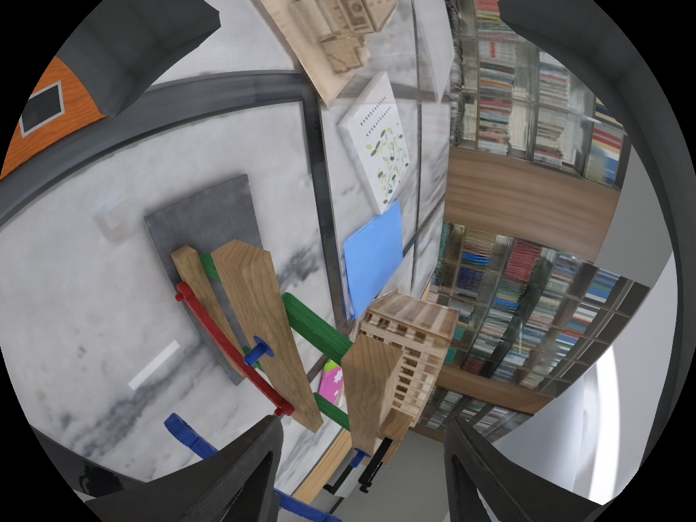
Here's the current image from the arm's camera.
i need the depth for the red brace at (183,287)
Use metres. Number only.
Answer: 0.206
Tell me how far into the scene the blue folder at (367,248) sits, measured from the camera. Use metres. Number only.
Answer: 0.588
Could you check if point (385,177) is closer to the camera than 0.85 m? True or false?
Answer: True.
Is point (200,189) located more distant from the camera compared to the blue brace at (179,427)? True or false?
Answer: True.
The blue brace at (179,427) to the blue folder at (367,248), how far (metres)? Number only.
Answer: 0.530
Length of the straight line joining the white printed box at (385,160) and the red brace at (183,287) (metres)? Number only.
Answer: 0.481
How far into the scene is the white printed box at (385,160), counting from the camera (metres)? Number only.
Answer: 0.530
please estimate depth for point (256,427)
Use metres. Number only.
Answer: 0.070
